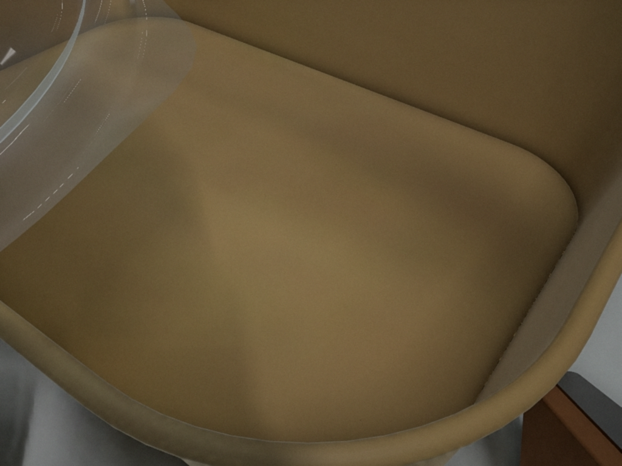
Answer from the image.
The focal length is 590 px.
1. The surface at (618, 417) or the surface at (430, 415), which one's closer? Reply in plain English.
The surface at (618, 417) is nearer.
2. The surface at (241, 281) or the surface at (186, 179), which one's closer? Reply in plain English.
The surface at (241, 281) is nearer.
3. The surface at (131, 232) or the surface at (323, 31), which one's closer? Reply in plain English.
The surface at (131, 232) is nearer.
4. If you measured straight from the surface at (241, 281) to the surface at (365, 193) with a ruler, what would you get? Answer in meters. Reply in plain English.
My estimate is 0.034 m.
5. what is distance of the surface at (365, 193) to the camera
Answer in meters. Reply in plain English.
The depth is 0.122 m.
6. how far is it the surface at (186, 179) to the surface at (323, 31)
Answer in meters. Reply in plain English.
Roughly 0.059 m.
